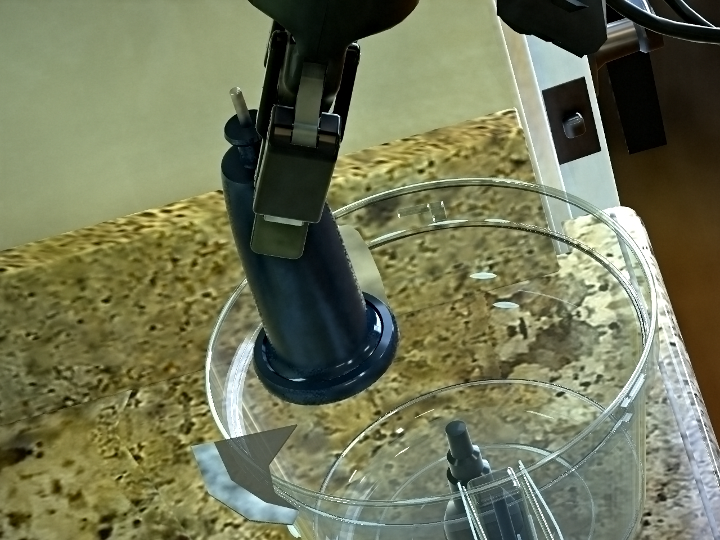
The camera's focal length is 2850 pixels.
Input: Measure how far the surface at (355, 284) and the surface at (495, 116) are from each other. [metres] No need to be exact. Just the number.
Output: 0.3
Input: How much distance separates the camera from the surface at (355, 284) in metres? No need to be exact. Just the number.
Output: 1.2
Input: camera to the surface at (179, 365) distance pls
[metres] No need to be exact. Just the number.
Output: 1.5
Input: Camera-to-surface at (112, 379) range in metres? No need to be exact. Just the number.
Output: 1.5
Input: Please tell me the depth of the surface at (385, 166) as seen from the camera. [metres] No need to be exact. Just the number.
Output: 1.5
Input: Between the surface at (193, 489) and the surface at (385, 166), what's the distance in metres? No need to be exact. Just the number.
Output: 0.2
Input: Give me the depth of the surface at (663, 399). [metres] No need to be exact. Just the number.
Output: 1.4
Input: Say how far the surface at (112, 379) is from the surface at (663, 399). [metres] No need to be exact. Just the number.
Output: 0.3
